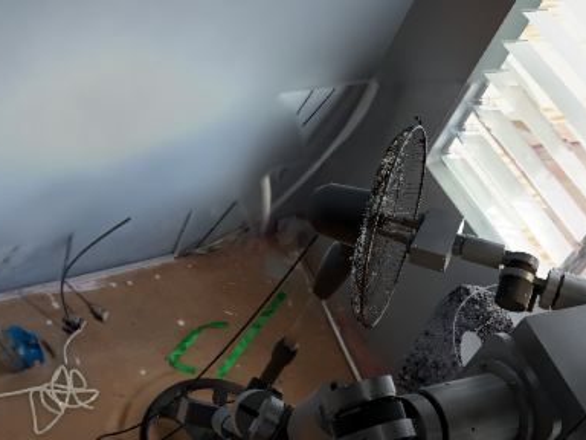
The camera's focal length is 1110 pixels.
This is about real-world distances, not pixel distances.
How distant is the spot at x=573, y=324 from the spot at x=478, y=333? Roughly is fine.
0.9 meters
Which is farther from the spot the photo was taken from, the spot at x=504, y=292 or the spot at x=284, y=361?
the spot at x=284, y=361
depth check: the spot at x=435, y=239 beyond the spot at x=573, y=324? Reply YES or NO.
YES
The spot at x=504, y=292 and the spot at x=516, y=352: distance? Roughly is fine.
0.6 meters
